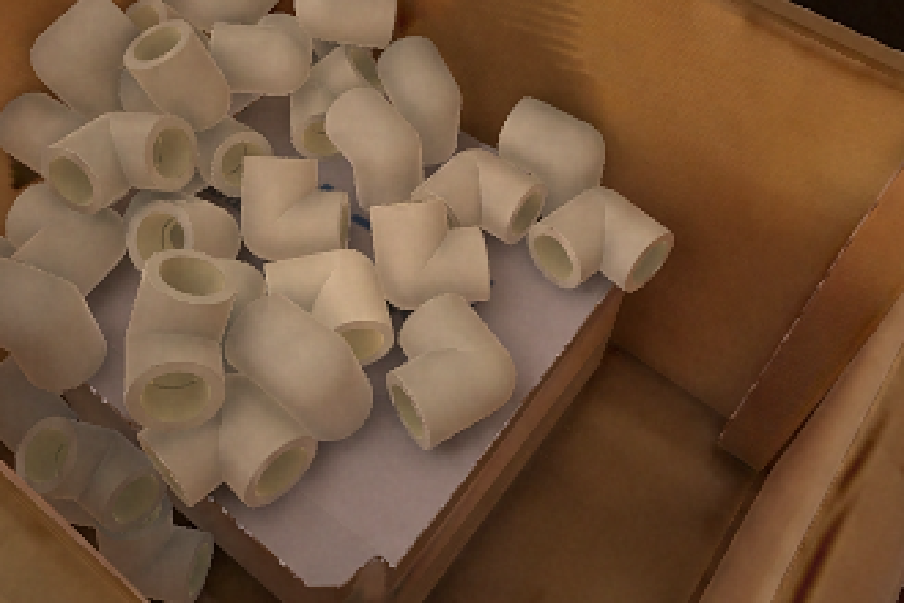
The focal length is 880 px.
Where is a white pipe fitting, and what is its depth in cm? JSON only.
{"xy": [201, 91], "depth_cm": 39.5}
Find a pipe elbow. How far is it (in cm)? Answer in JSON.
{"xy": [475, 198], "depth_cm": 40.2}
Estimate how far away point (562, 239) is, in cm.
38.1
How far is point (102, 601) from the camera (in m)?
0.19
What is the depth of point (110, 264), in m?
0.39
